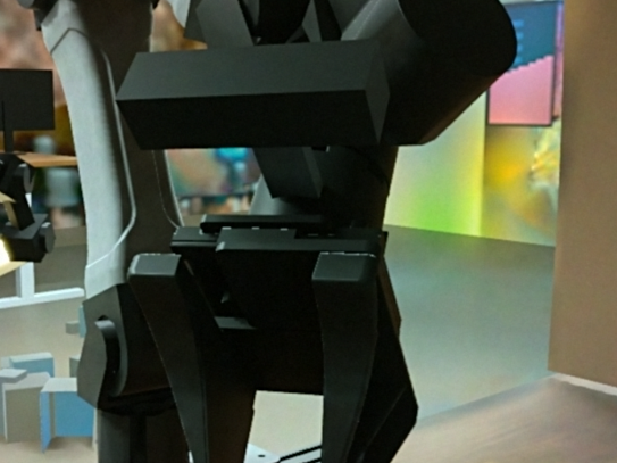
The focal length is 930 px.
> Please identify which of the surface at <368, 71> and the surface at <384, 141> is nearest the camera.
the surface at <368, 71>
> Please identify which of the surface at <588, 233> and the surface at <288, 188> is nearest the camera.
the surface at <288, 188>
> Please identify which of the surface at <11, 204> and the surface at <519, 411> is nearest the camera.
the surface at <519, 411>
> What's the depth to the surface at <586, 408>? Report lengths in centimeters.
92.9 cm
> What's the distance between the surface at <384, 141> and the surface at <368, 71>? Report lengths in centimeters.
10.4 cm
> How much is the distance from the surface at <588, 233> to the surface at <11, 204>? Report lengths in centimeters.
102.2 cm
